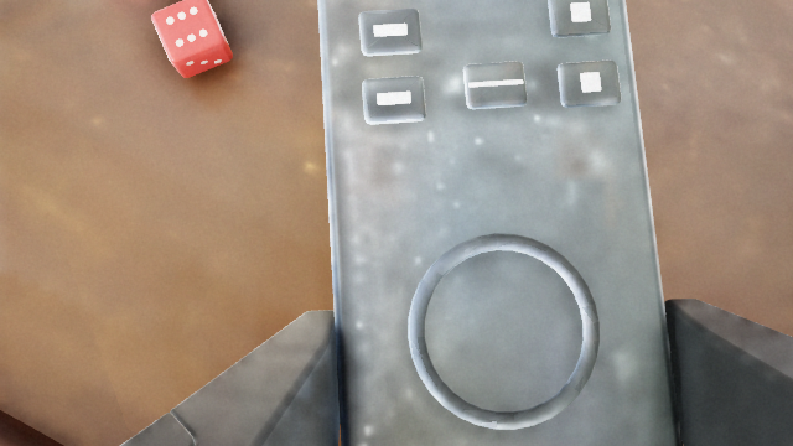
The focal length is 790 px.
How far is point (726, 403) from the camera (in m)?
0.087
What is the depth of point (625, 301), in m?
0.100
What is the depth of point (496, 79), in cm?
10.2
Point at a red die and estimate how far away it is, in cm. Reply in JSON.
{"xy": [196, 34], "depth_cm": 19.0}
